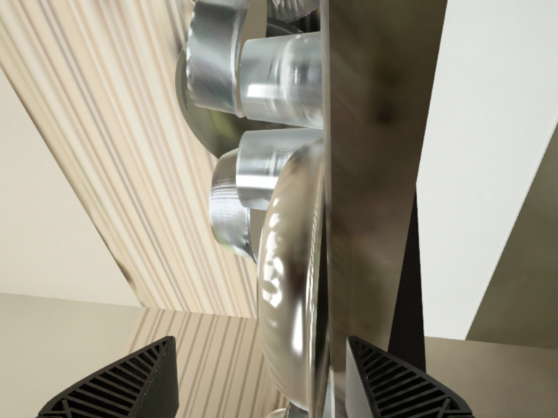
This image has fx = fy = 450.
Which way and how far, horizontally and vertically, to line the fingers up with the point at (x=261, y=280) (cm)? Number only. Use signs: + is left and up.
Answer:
0.2, 1.2
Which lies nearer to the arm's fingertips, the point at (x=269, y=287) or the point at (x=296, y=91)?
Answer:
point at (x=269, y=287)
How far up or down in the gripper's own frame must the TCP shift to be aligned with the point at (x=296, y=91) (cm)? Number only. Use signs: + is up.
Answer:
12.3
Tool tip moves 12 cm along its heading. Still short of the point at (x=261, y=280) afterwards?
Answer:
no
